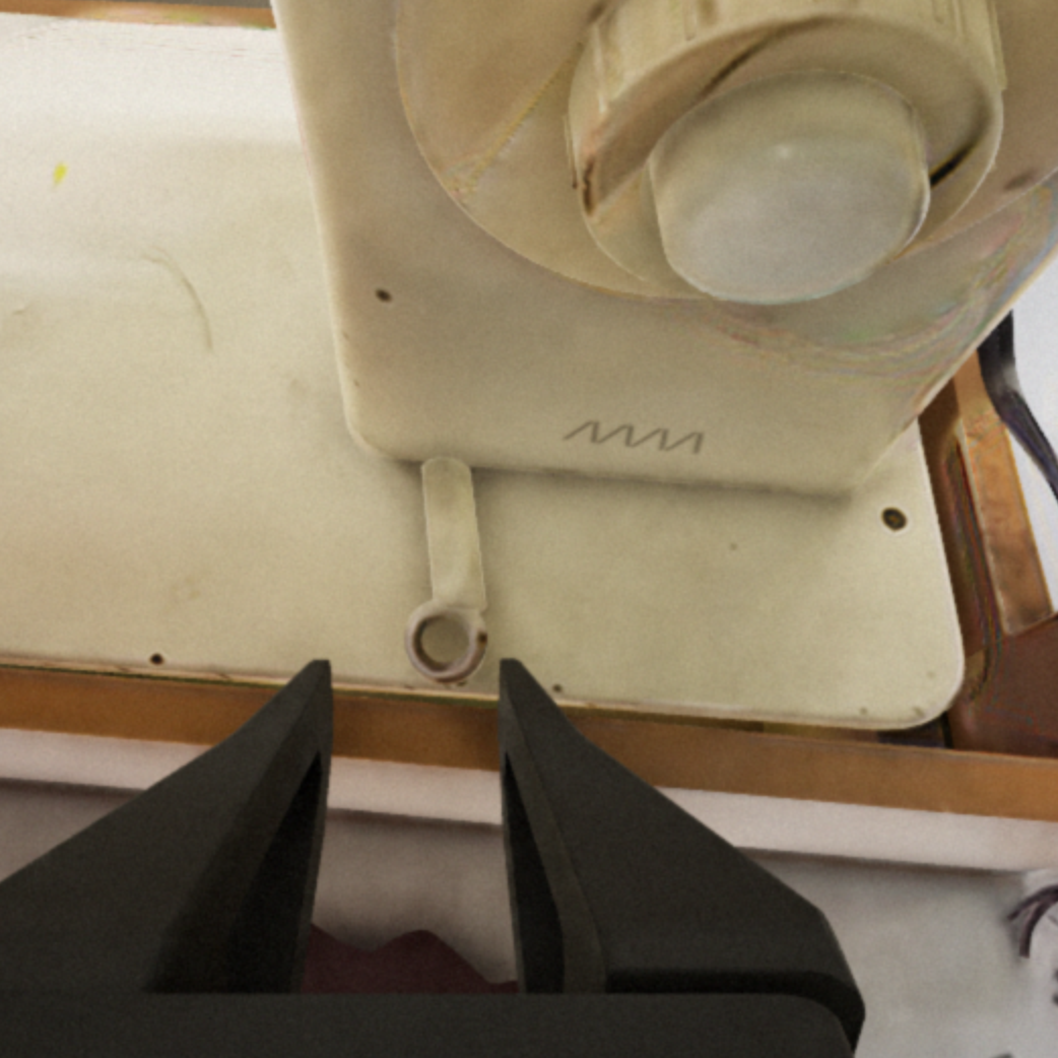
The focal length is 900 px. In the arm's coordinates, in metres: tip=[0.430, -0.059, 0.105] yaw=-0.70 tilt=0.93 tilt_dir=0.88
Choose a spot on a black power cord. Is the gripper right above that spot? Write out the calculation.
Black power cord: pixel (994, 348)
Where the gripper would land: (418, 709)
Error right in the picture ≈ 0.127 m
Error up in the picture ≈ 0.079 m
Picture right, in the arm's axes = (cos(yaw), sin(yaw)) = (cos(-0.70), sin(-0.70)) = (0.765, -0.644)
Picture up, in the arm's axes = (-sin(yaw), cos(yaw)) = (0.644, 0.765)
Move = error right * picture right + error up * picture up = 0.127 * (0.765, -0.644) + 0.079 * (0.644, 0.765) = (0.148, -0.021) m
Goal = tip + move = (0.430, -0.059) + (0.148, -0.021) = (0.578, -0.080) m
Length of the move = sqrt(0.148^2 + (-0.021)^2) = 0.149 m
Lined up (within 0.02 m)? 0.149 >= 0.02, so no
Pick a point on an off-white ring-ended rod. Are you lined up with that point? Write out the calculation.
Off-white ring-ended rod: pixel (445, 522)
Where the gripper would land: (418, 709)
Error right in the picture ≈ 0.006 m
Error up in the picture ≈ 0.032 m
Picture right, in the arm's axes = (cos(yaw), sin(yaw)) = (cos(-0.70), sin(-0.70)) = (0.765, -0.644)
Picture up, in the arm's axes = (-sin(yaw), cos(yaw)) = (0.644, 0.765)
Move = error right * picture right + error up * picture up = 0.006 * (0.765, -0.644) + 0.032 * (0.644, 0.765) = (0.025, 0.021) m
Goal = tip + move = (0.430, -0.059) + (0.025, 0.021) = (0.455, -0.038) m
Length of the move = sqrt(0.025^2 + 0.021^2) = 0.033 m
Lined up (within 0.02 m)? 0.033 >= 0.02, so no
